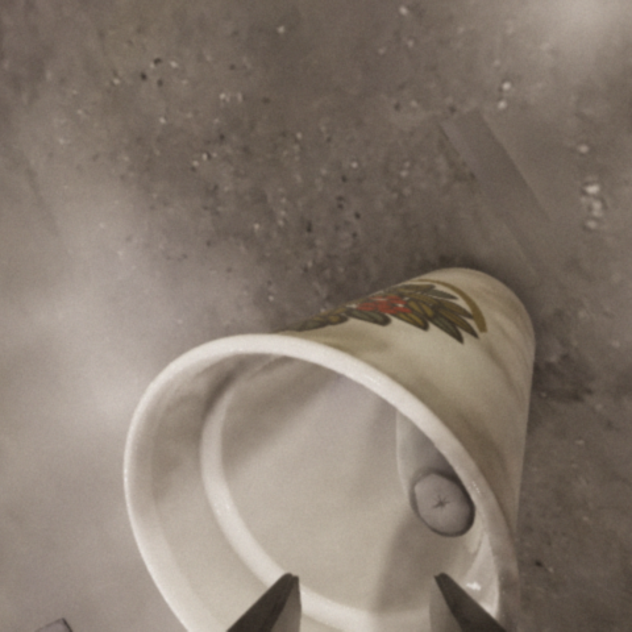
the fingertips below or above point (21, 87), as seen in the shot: below
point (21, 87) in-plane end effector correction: 194 mm left, then 54 mm up
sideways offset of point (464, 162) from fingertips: 41 mm right
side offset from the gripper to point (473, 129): 44 mm right
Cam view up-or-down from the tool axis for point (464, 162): up
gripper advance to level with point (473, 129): 161 mm
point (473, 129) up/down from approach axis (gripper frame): 52 mm up
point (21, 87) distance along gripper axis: 268 mm
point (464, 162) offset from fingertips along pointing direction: 159 mm
